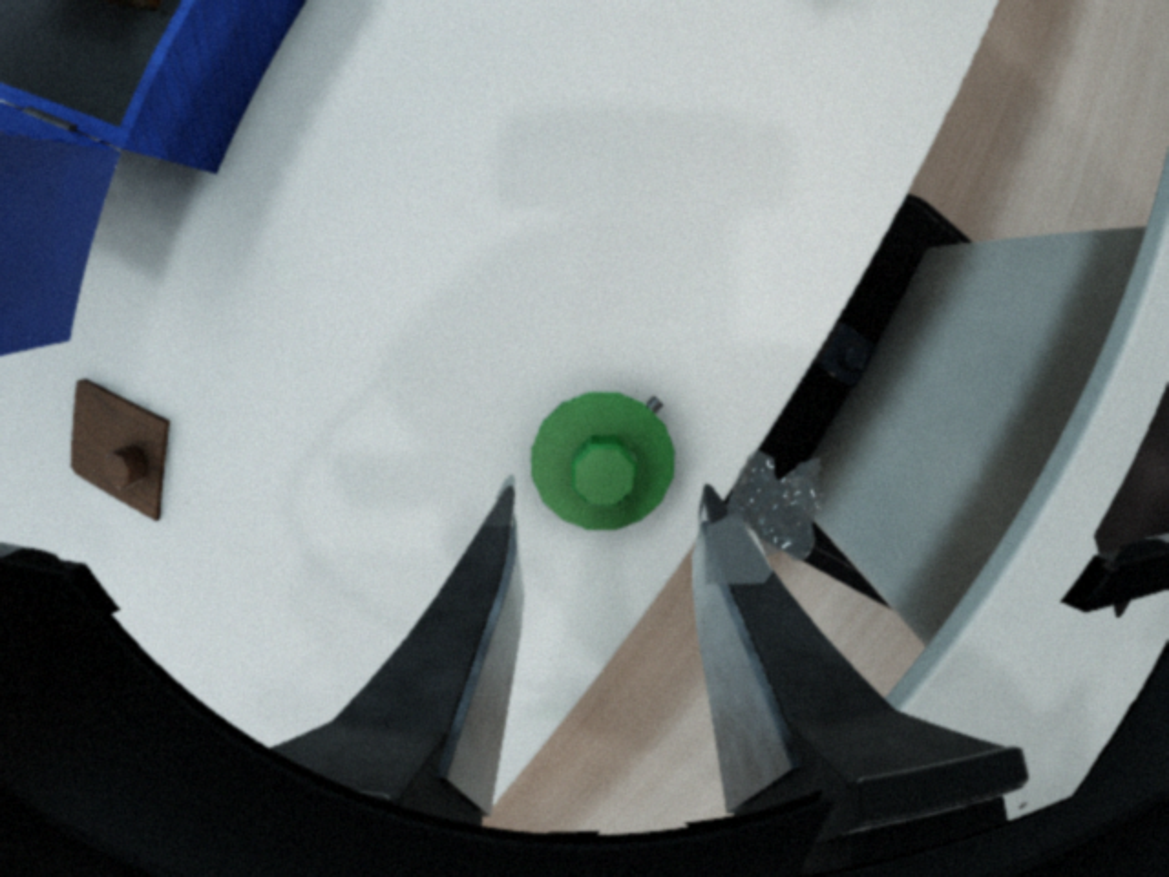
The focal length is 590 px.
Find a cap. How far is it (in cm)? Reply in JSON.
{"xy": [596, 457], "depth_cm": 14.2}
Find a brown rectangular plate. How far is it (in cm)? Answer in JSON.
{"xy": [121, 432], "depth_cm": 16.4}
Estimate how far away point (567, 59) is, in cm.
14.2
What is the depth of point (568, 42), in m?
0.14
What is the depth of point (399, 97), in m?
0.14
